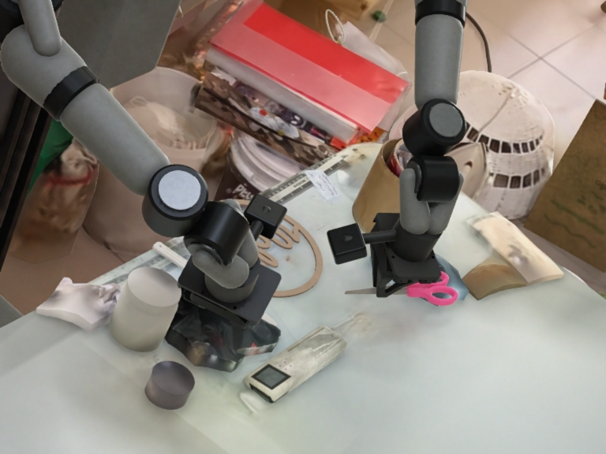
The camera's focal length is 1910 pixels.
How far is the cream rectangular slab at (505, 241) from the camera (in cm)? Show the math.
Physical span ≈ 13.9 cm
Edges: (477, 215), (546, 280)
Span in pixels = √((546 - 477)² + (280 - 215)²) = 95 px
Distance = focal length × physical span / span in pixels = 1910 × 13.9 / 95 = 279.5 cm
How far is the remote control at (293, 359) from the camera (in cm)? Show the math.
Physical span ≈ 4.8 cm
Edges: (286, 348), (307, 378)
Span in pixels = √((307 - 286)² + (378 - 348)²) = 37 px
Distance = focal length × physical span / span in pixels = 1910 × 4.8 / 37 = 247.8 cm
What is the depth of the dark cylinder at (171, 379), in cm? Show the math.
Physical span ≈ 6.1 cm
Edges: (158, 407), (180, 364)
Span in pixels = √((180 - 158)² + (407 - 364)²) = 48 px
Distance = focal length × physical span / span in pixels = 1910 × 6.1 / 48 = 242.7 cm
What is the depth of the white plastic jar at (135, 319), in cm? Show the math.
Physical span ≈ 6.9 cm
Edges: (113, 310), (166, 331)
Span in pixels = √((166 - 113)² + (331 - 310)²) = 57 px
Distance = focal length × physical span / span in pixels = 1910 × 6.9 / 57 = 231.2 cm
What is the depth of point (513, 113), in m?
4.22
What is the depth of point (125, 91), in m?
3.69
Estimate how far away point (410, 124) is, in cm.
236.0
